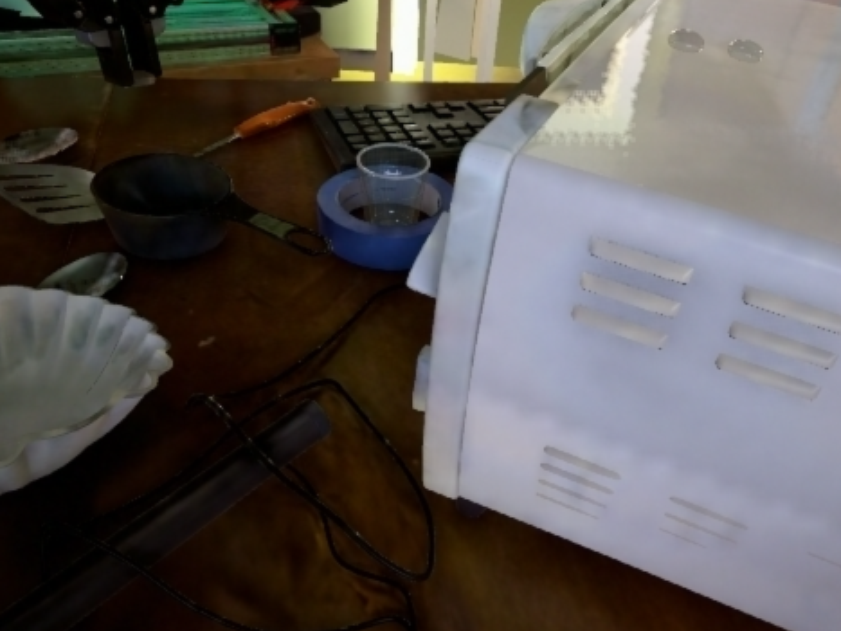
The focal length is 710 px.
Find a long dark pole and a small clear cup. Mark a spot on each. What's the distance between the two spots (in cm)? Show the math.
Long dark pole: pixel (45, 626), depth ≈ 24.8 cm
Small clear cup: pixel (391, 190), depth ≈ 50.0 cm
Difference across the image ≈ 20.1 cm
Depth difference = 50.0 − 24.8 = 25.2 cm
Total distance = √(difference across the image² + depth difference²) = √(20.1² + 25.2²) = 32.2 cm
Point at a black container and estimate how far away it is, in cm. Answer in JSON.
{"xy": [153, 188], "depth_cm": 52.1}
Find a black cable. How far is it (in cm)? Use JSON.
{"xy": [431, 529], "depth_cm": 31.6}
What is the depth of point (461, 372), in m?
0.28
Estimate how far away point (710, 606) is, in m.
0.34
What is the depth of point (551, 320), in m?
0.26
